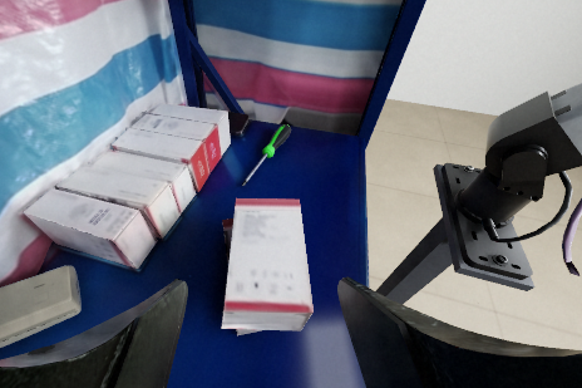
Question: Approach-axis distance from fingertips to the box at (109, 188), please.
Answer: Around 180 millimetres to go.

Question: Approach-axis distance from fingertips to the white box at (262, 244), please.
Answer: Around 79 millimetres to go.

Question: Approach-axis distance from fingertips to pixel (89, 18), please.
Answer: Around 327 millimetres to go.

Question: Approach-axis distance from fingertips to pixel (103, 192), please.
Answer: Around 173 millimetres to go.

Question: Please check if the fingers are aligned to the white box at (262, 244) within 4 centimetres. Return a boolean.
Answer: False

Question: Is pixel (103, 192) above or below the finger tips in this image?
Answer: Pixel (103, 192) appears above the finger tips in the image.

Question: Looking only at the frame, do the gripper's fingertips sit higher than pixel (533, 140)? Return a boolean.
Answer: False.

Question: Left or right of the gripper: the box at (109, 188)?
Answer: Left for the box at (109, 188).

